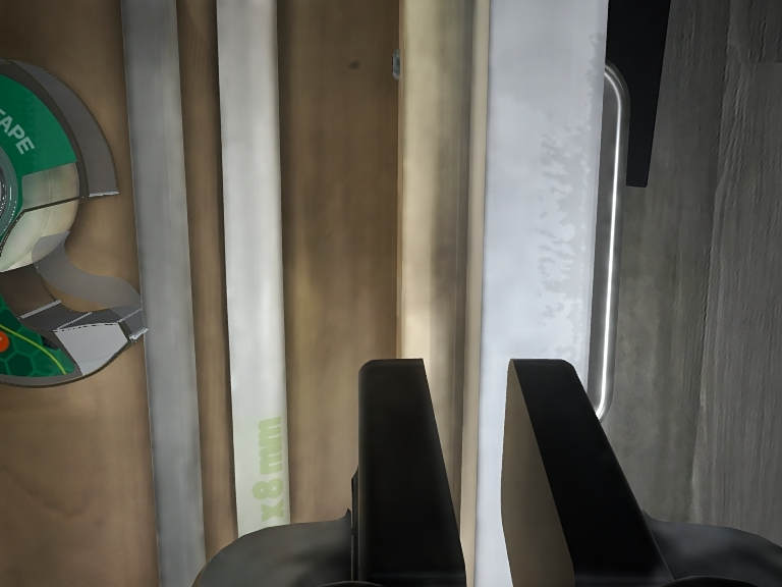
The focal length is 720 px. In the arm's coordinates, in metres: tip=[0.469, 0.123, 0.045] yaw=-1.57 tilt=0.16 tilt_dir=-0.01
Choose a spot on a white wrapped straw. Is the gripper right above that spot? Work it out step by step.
White wrapped straw: at (257, 31)
Where the gripper would land: (433, 325)
Gap right in the image: about -0.045 m
Gap up in the image: about 0.067 m
Image right, in the arm's axes = (cos(yaw), sin(yaw)) = (cos(-1.57), sin(-1.57)) = (0.001, -1.000)
Image up, in the arm's axes = (-sin(yaw), cos(yaw)) = (1.000, 0.001)
Move = gap right * image right + gap up * image up = -0.045 * (0.001, -1.000) + 0.067 * (1.000, 0.001) = (0.067, 0.045) m
Goal = tip + move = (0.469, 0.123) + (0.067, 0.045) = (0.536, 0.168) m
Length of the move = sqrt(0.067^2 + 0.045^2) = 0.081 m
Lined up (within 0.02 m)? 0.081 >= 0.02, so no
